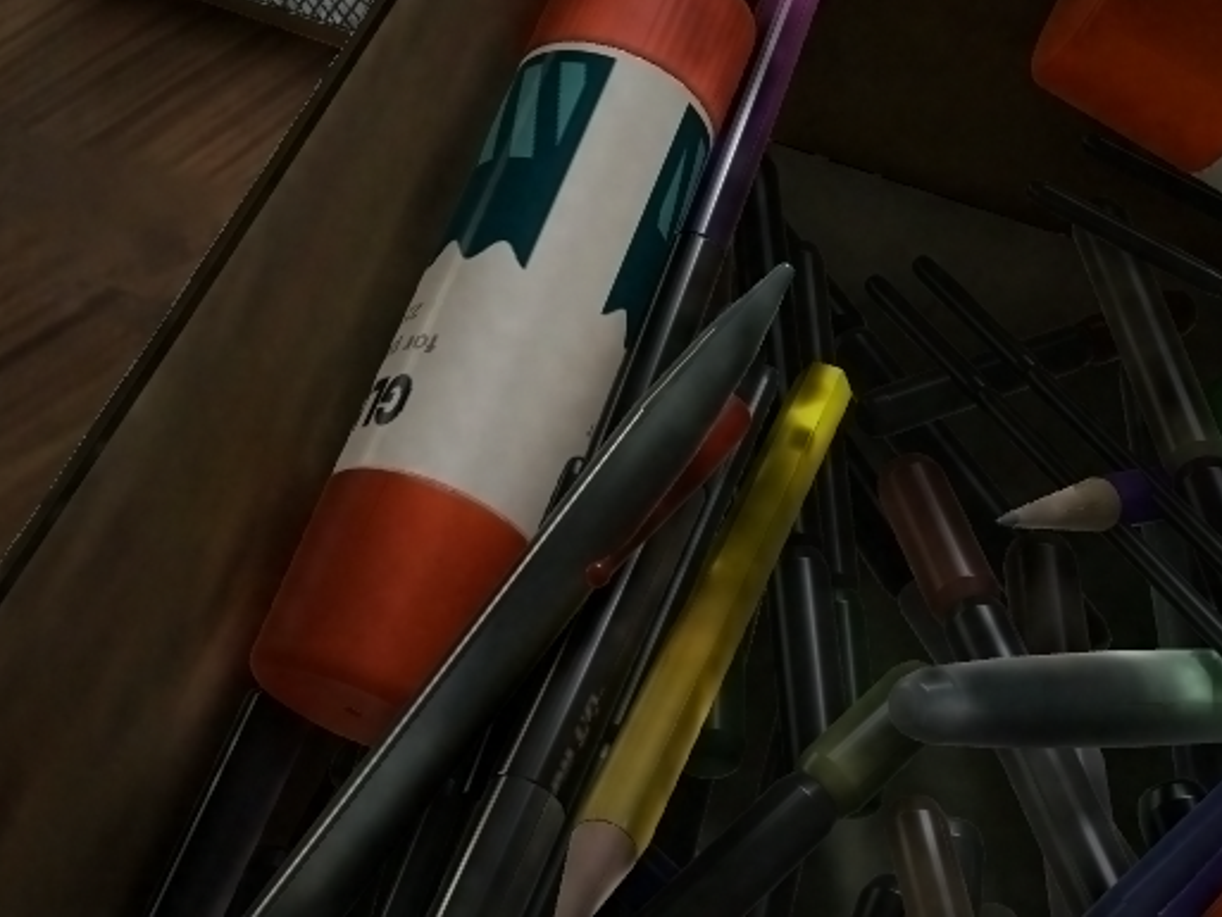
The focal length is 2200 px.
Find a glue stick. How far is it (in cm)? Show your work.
Pixel: (658, 27)
Edge pixels: (462, 191), (654, 279)
Size in pixels = sqrt((654 - 462)^2 + (279 - 191)^2) = 211 px
True size: about 2.6 cm
Depth = focal length * true size / size in pixels = 2200 * 2.6 / 211 = 27.1 cm
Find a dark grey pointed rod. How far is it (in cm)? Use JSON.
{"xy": [484, 691], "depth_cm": 23.0}
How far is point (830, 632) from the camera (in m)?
0.282
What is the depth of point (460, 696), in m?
0.230
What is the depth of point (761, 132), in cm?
28.3
